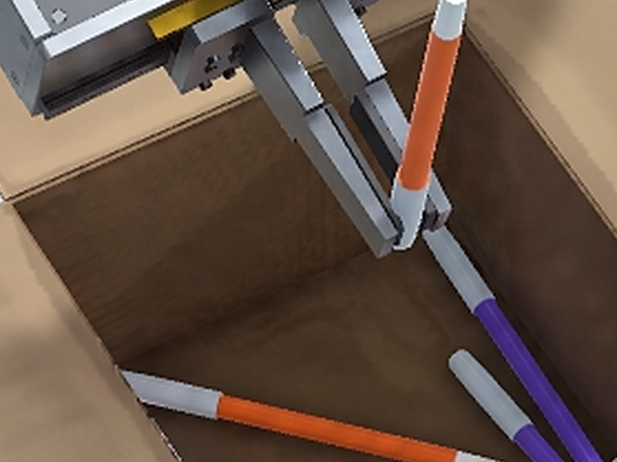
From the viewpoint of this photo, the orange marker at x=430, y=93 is 1.5m away.
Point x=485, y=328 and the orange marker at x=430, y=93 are 0.5m apart.
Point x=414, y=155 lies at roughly 1.5m from the camera.
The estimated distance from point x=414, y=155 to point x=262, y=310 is 0.5m.
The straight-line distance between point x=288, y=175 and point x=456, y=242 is 0.1m.
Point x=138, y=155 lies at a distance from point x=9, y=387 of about 0.1m.
